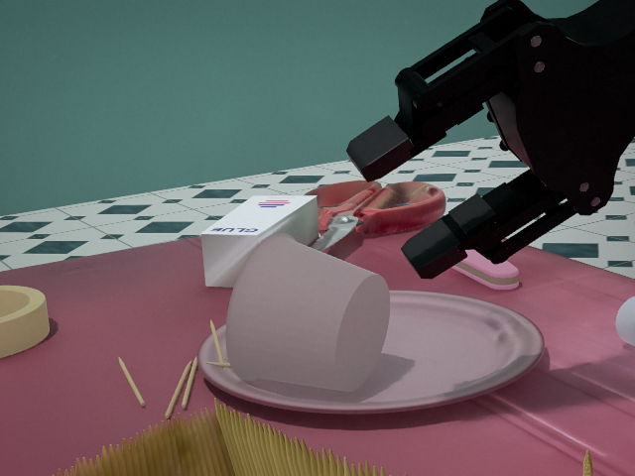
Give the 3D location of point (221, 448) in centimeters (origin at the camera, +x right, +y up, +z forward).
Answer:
(-2.3, -5.1, 25.6)

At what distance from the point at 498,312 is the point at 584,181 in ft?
0.427

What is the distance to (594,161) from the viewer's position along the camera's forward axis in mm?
390

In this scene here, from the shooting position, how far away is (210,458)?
0.834ft

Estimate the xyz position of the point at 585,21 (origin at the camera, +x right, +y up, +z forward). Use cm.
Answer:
(9.6, 7.7, 37.6)

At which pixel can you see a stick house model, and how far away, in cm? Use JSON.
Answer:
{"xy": [254, 445], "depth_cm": 24.3}

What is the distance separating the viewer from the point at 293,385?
45.3 cm

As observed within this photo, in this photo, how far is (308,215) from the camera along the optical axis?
2.204 ft

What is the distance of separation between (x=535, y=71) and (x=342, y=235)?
309mm

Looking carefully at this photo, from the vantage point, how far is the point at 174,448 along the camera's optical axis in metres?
0.247

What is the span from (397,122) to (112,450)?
17.7 centimetres

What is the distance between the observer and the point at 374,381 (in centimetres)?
45.2

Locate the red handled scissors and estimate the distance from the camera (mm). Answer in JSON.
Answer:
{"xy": [349, 214], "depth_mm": 705}

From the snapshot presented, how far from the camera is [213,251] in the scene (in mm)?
605

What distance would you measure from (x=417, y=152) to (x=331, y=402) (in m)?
0.113

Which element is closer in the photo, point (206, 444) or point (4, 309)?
point (206, 444)

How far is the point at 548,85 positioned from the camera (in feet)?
1.191

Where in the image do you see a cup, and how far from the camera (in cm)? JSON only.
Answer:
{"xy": [316, 310], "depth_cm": 42.0}

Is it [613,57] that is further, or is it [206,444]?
[613,57]

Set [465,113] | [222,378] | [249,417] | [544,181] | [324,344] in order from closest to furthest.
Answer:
[249,417] → [465,113] → [544,181] → [324,344] → [222,378]
